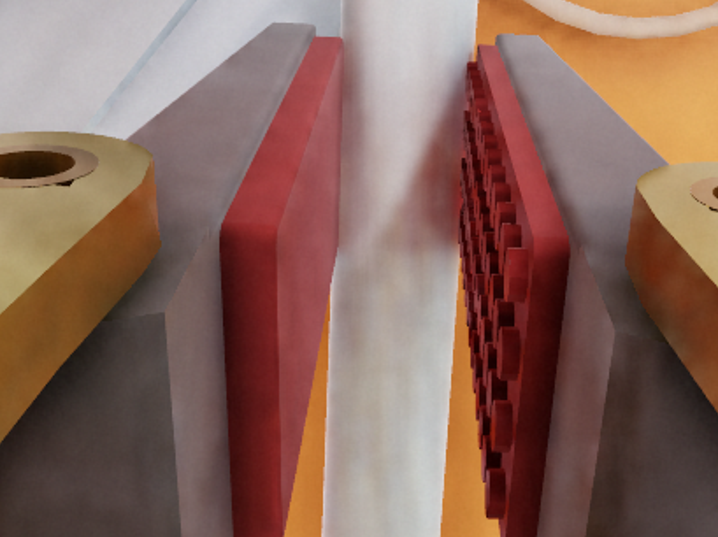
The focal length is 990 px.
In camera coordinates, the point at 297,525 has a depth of 15.4 cm.
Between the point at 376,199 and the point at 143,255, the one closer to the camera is the point at 143,255.
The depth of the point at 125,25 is 14.1 cm.
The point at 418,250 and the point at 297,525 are 6.8 cm apart.
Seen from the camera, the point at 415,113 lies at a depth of 10.1 cm.
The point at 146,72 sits 14.5 cm from the camera.
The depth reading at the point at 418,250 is 10.3 cm.
